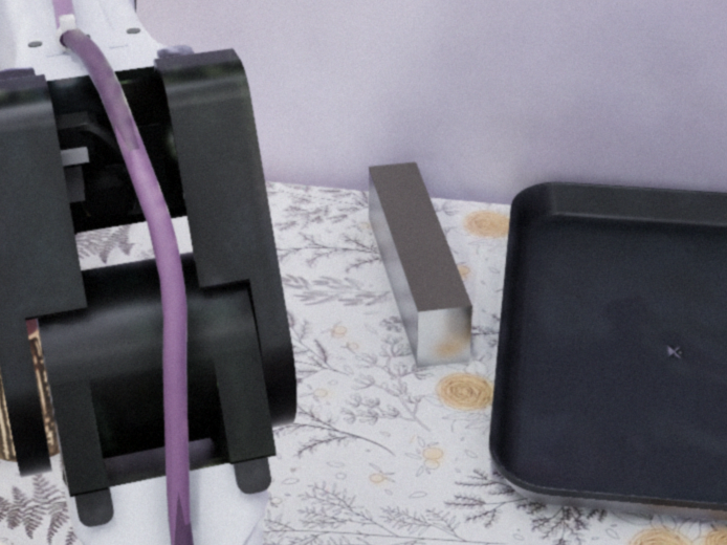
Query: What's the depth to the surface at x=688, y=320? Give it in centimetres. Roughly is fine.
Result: About 109 centimetres
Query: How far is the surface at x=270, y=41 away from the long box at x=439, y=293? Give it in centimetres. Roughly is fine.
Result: About 27 centimetres
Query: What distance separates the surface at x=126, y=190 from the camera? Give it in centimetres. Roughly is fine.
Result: About 49 centimetres
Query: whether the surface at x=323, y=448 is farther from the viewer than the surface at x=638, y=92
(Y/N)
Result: N
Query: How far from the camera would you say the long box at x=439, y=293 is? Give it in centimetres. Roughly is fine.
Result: About 104 centimetres
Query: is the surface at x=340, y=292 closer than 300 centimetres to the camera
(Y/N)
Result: Y
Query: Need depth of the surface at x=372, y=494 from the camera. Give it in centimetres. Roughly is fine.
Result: About 95 centimetres
